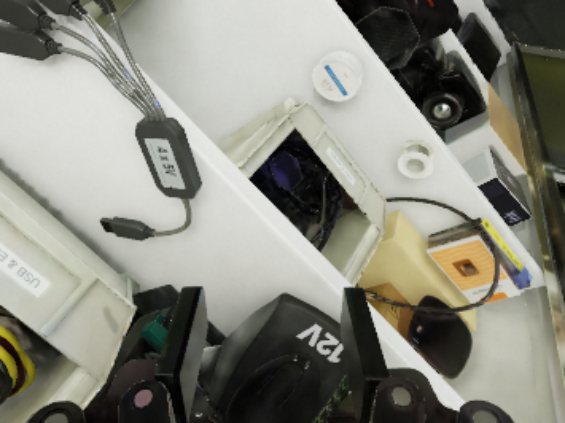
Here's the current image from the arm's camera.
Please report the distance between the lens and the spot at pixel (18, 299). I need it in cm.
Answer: roughly 27.2 cm
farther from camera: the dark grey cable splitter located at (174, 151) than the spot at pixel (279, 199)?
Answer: nope
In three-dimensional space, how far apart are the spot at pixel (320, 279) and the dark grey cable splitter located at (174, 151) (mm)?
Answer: roughly 128 mm
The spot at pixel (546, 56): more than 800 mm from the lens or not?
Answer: yep
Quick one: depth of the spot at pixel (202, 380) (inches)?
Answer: roughly 14.2 in
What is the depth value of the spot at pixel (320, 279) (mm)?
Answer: roughly 283 mm
